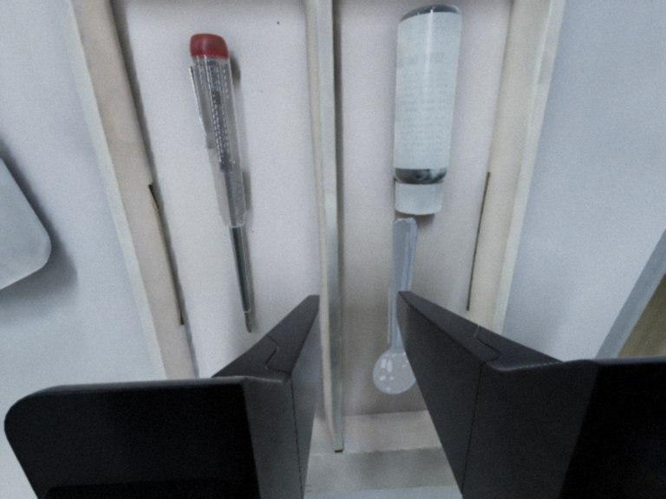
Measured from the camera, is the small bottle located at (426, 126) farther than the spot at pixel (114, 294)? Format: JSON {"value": false}
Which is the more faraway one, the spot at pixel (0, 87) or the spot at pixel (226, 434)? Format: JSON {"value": "spot at pixel (0, 87)"}
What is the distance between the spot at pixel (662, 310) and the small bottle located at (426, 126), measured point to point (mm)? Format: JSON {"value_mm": 1499}
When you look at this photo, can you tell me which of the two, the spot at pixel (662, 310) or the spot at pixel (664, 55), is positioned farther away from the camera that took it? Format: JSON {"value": "spot at pixel (662, 310)"}
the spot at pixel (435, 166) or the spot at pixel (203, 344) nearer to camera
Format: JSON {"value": "spot at pixel (435, 166)"}
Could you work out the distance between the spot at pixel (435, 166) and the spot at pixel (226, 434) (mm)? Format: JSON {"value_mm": 122}
